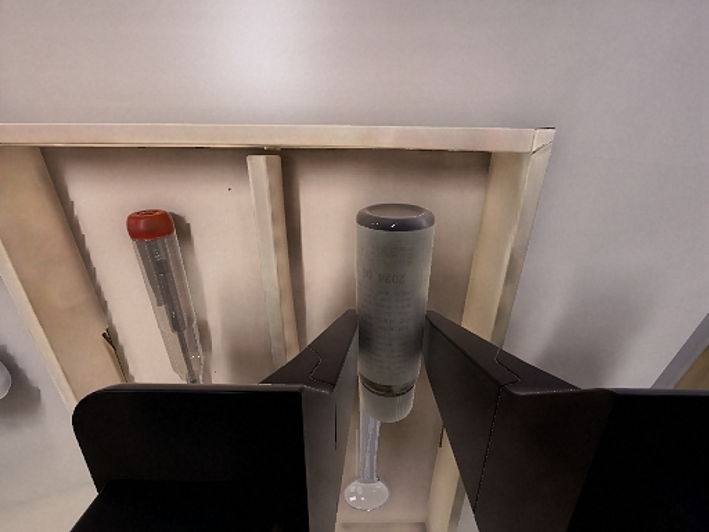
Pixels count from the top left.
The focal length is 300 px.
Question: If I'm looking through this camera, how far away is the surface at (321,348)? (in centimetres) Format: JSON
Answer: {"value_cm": 7.5}

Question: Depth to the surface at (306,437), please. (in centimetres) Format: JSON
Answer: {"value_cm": 4.0}

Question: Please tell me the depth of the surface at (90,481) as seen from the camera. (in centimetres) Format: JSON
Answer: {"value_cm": 19.2}

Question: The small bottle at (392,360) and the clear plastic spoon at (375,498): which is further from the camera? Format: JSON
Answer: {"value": "clear plastic spoon"}

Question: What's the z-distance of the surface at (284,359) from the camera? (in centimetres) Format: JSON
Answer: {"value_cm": 12.1}

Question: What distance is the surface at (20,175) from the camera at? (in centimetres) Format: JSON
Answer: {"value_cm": 10.4}

